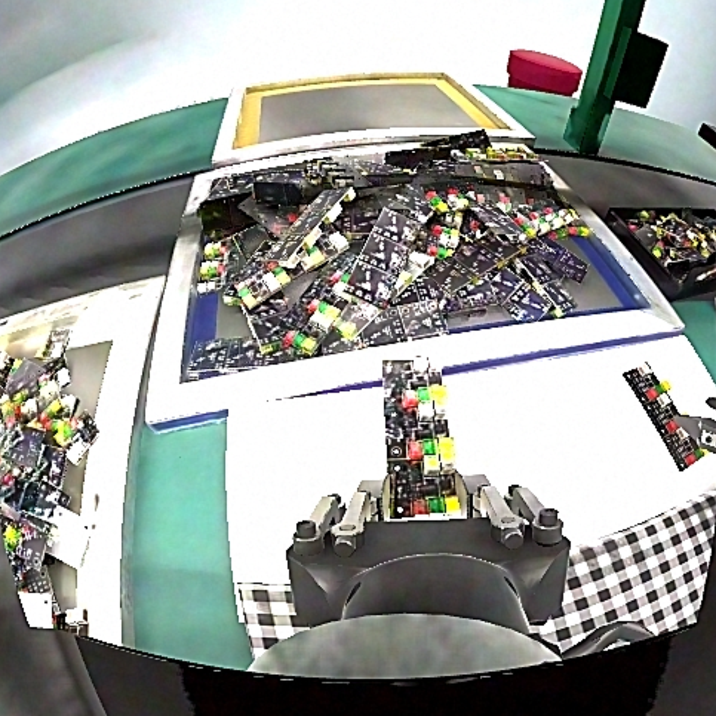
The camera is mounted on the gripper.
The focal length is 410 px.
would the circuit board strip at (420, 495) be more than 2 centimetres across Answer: Yes
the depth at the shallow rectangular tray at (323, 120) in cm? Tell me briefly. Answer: Close to 60.0 centimetres.
